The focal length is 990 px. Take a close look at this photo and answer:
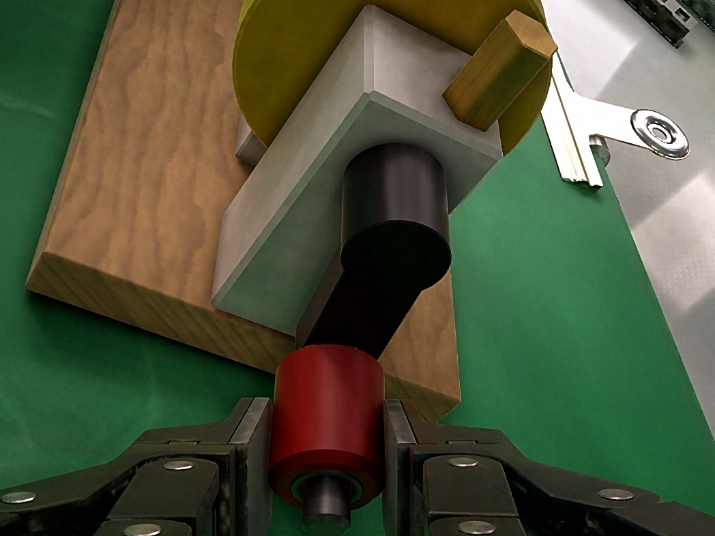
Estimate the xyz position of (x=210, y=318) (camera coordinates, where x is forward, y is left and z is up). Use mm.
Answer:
(199, 30, -10)

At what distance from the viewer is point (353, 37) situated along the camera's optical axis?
17.6 centimetres

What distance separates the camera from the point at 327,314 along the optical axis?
0.170 metres

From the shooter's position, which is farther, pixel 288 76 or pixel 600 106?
pixel 600 106

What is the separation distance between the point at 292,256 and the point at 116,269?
3.5 cm

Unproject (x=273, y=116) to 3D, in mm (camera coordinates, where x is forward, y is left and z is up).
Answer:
(198, 17, 30)

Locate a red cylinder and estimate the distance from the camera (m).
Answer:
(306, 436), 0.161 m

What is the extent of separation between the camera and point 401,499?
139mm

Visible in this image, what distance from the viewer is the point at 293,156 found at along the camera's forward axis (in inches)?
7.20

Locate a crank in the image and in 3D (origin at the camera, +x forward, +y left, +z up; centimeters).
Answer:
[388,184], at (15.9, -0.5, 1.3)

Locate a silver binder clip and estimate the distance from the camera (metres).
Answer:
[570,133], 0.349 metres

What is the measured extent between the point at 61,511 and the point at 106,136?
118 mm

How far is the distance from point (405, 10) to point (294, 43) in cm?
2.2

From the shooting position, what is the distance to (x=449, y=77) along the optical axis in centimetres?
17.5

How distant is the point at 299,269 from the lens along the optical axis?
19.0 centimetres

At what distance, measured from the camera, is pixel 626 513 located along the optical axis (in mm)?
104

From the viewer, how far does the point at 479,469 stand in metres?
0.124

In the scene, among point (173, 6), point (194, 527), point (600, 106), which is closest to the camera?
point (194, 527)

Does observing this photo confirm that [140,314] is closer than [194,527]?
No

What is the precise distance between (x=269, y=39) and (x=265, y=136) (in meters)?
0.024
